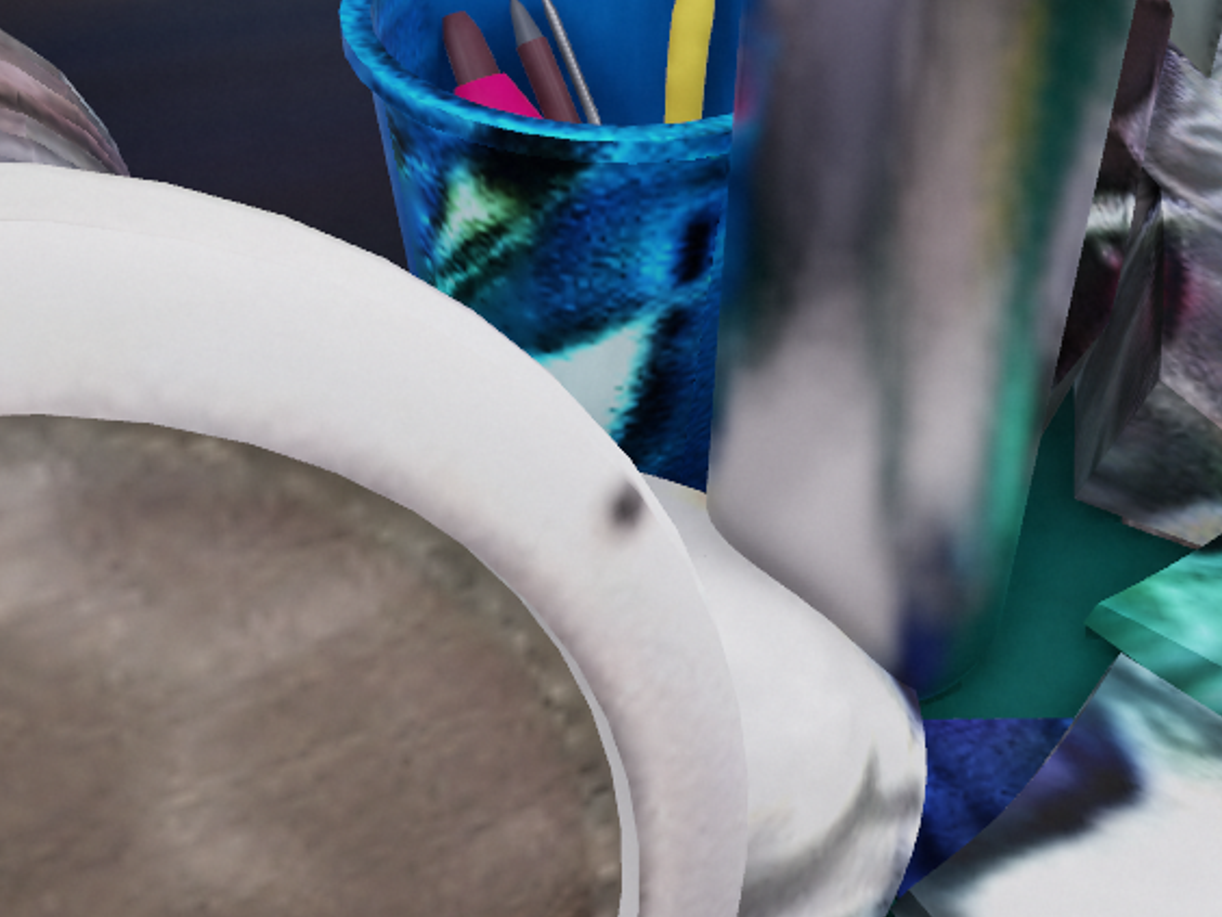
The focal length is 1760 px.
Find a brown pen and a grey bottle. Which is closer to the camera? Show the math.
Brown pen: pixel (544, 66), depth ≈ 43.3 cm
Grey bottle: pixel (850, 246), depth ≈ 31.5 cm
Compare the depths: 31.5 < 43.3
Closer: grey bottle
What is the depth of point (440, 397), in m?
0.19
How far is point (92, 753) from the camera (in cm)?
19.2
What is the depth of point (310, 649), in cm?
19.9
